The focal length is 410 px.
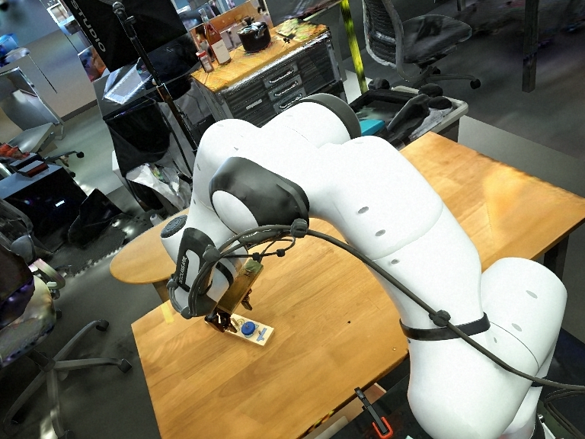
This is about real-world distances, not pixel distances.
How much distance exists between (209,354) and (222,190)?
2.549 feet

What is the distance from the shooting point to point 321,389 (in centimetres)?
92.9

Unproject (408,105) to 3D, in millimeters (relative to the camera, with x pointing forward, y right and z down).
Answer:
(1994, 559, -548)

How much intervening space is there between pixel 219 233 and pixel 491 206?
843 mm

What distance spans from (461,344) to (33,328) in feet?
6.149

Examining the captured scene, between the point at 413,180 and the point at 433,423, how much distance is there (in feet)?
0.839

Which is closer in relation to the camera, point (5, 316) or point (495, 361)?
point (495, 361)

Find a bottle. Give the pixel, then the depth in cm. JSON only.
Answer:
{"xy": [221, 54], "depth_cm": 220.7}

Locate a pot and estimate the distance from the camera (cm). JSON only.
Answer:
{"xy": [249, 42], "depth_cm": 219.0}

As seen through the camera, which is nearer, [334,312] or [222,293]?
[222,293]

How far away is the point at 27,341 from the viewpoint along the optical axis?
173.2 centimetres

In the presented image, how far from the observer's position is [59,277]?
2.033m

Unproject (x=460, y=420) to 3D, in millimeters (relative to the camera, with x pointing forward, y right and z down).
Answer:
(418, 169, 202)

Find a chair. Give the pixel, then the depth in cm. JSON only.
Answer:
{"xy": [44, 317], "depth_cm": 179.2}

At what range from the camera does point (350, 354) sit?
965mm

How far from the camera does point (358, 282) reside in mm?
1107

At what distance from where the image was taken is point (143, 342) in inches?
47.24

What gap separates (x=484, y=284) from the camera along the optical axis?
509 millimetres

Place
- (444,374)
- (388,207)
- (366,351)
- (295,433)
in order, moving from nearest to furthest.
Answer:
(388,207)
(444,374)
(295,433)
(366,351)

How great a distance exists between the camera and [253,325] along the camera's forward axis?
109.0cm
